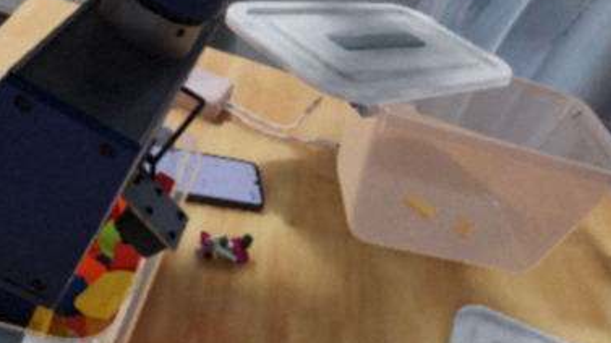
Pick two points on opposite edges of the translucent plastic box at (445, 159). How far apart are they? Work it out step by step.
True size ≈ 28.8 cm
Endpoints: (342, 138), (610, 194)
Size in pixels = sqrt((610 - 342)^2 + (194 - 138)^2) = 274 px
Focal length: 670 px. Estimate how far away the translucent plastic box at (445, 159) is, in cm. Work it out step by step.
Depth = focal length * true size / size in pixels = 670 * 28.8 / 274 = 70.4 cm
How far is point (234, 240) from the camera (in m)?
0.621
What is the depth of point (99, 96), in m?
0.213
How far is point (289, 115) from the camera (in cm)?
86.9
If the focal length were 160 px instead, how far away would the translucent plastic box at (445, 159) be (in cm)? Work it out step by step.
Depth = focal length * true size / size in pixels = 160 * 28.8 / 274 = 16.8 cm
